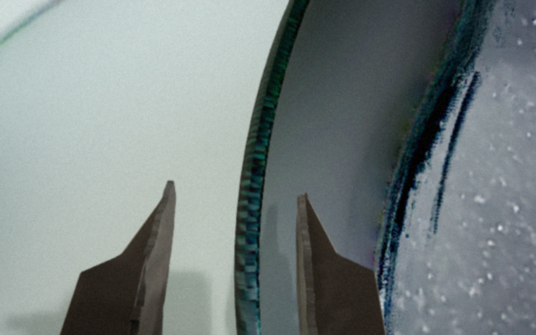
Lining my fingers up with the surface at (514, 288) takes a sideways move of 11.2 cm to the right.
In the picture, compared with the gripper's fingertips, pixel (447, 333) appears lower.
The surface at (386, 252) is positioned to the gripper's right.
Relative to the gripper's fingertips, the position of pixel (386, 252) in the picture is lower.
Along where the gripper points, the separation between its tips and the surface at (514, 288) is 7.4 cm.
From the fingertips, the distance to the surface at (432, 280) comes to 13.4 cm.
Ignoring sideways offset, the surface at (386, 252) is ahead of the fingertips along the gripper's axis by 6.7 cm.
